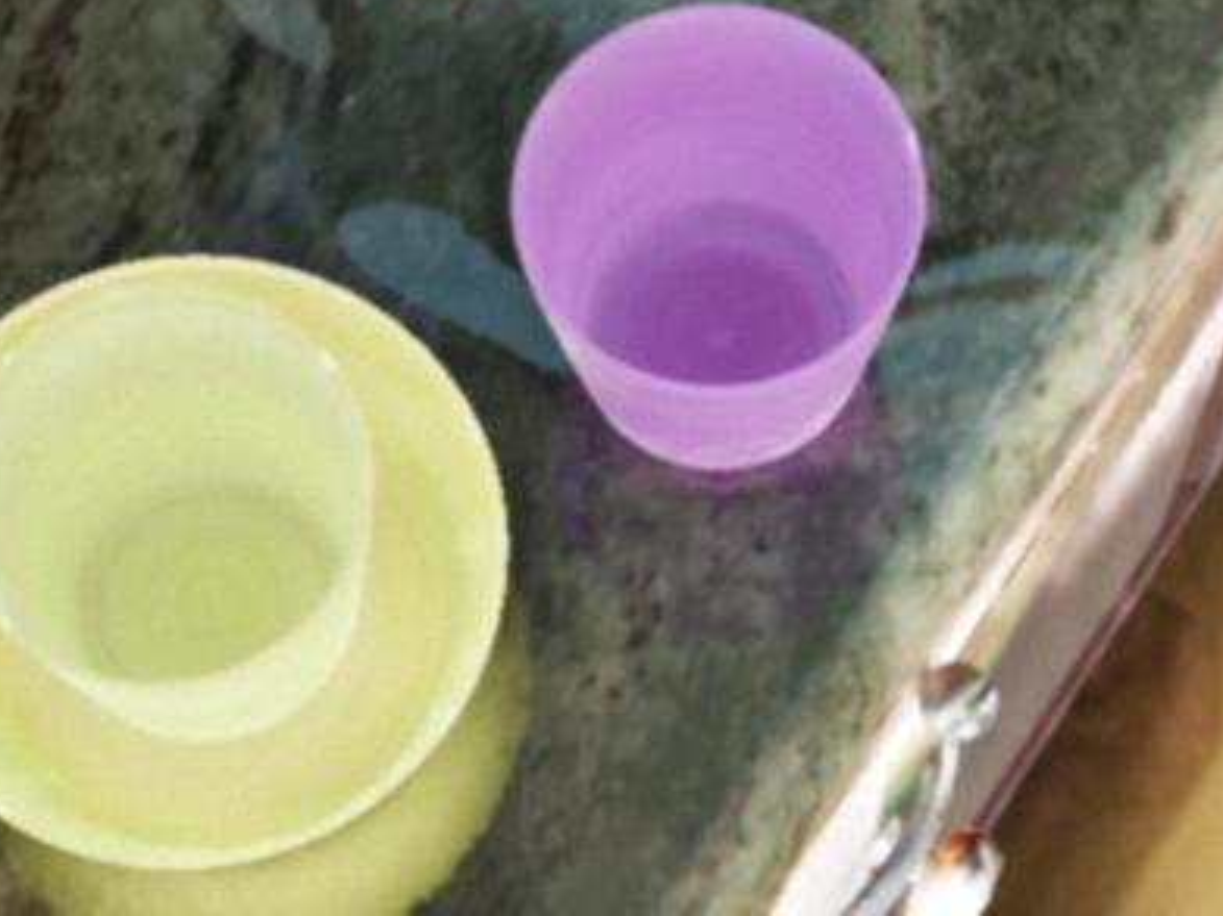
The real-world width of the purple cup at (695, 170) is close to 7.7 cm.
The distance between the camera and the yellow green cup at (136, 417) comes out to 91.0 cm.
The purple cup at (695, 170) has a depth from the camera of 94.2 cm.
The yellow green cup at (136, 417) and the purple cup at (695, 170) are 12.2 cm apart.
